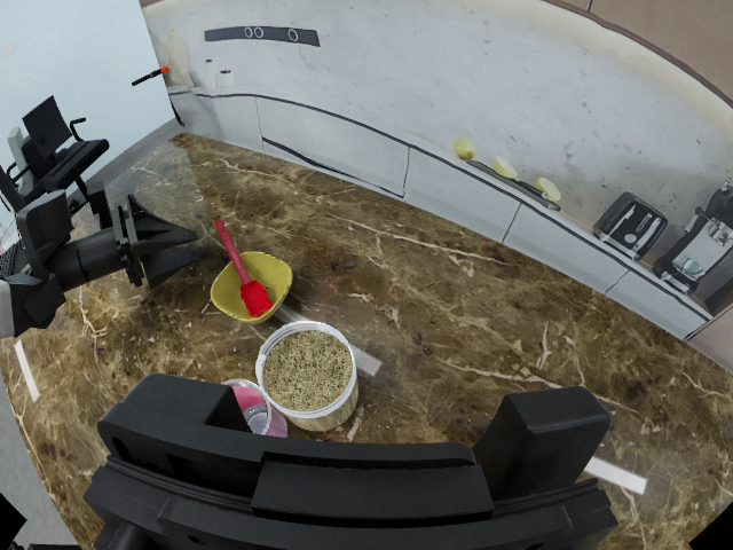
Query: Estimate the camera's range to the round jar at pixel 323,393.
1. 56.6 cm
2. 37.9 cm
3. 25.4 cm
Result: 3.
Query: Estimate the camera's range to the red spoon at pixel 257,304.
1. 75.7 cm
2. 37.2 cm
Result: 2.
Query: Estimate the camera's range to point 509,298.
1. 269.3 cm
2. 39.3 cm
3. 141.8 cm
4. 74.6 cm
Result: 2.
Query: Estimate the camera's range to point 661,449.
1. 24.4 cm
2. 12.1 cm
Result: 1.
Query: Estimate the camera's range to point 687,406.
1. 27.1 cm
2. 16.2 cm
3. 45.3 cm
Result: 1.
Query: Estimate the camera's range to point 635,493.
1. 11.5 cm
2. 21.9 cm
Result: 2.
